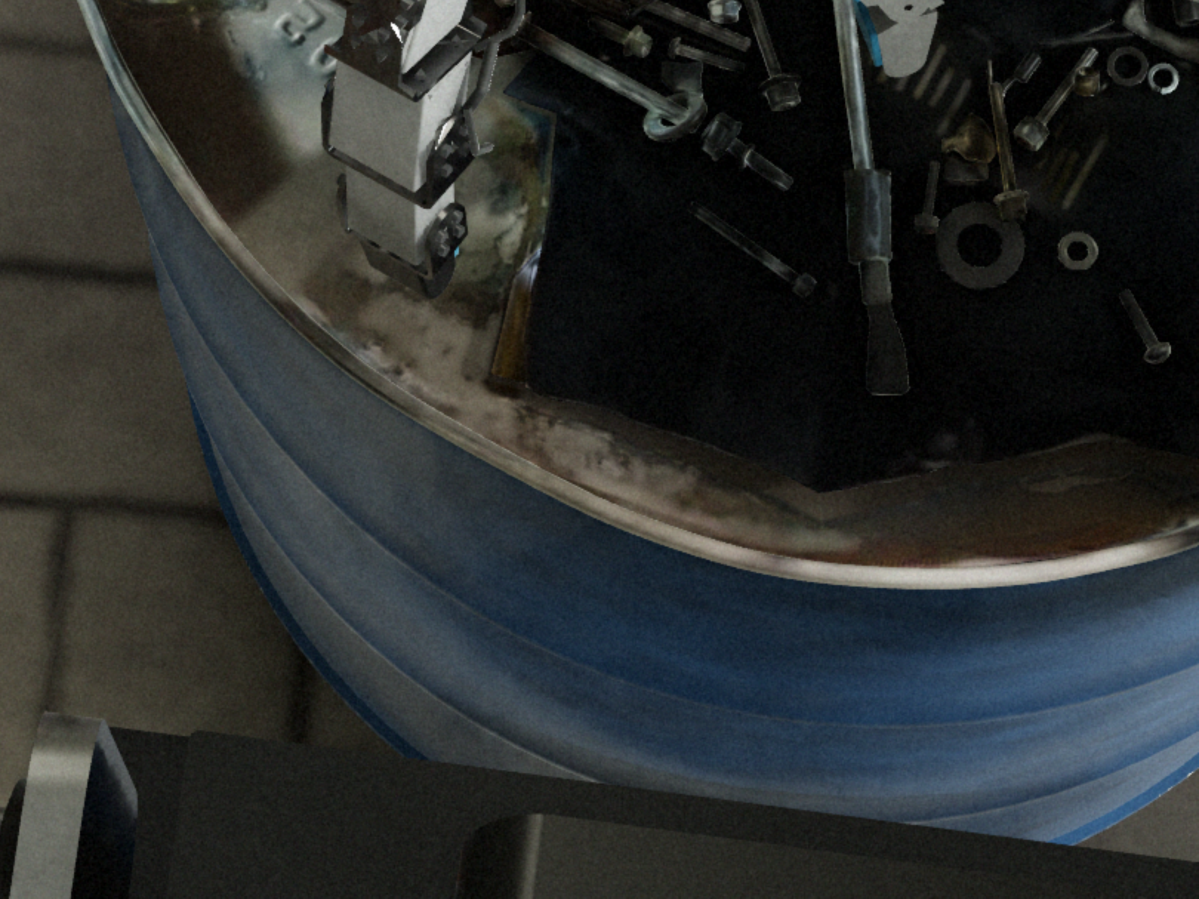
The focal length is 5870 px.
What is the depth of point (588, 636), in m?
2.145
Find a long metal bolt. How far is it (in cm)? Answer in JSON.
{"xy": [564, 51], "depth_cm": 191.4}
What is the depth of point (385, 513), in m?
2.154
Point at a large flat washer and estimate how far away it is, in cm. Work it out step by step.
Position in the image: (956, 222)
Opposite edges: (934, 245), (1023, 245)
Apparent size = 1023 - 934 = 89 px
True size: about 2.9 cm
Depth = focal length * true size / apparent size = 5870 * 2.9 / 89 = 191.3 cm
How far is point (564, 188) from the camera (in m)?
1.909
